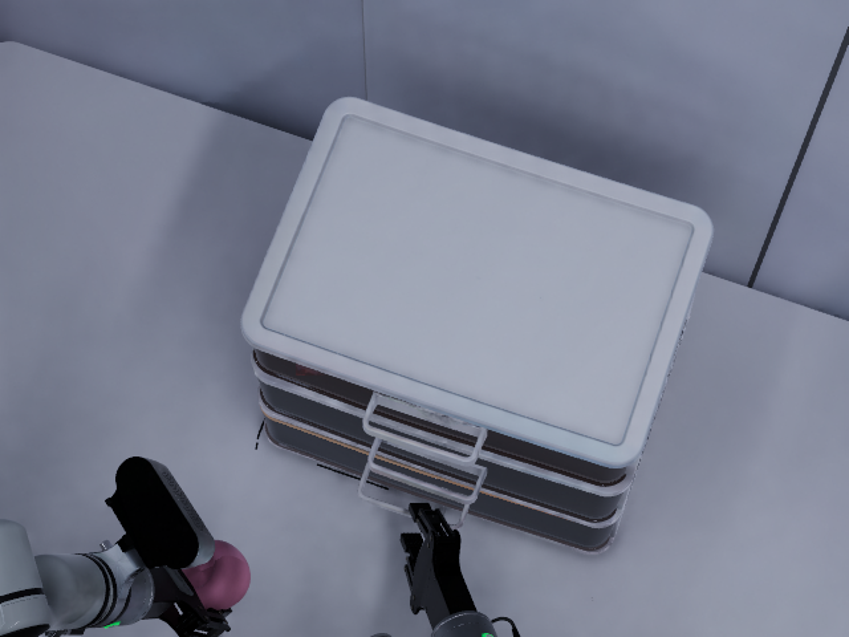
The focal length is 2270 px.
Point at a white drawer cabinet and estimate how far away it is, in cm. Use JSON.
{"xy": [426, 351], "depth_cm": 184.6}
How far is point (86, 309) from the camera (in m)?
2.167
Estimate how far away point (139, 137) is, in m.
2.229
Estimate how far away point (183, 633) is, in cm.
186.6
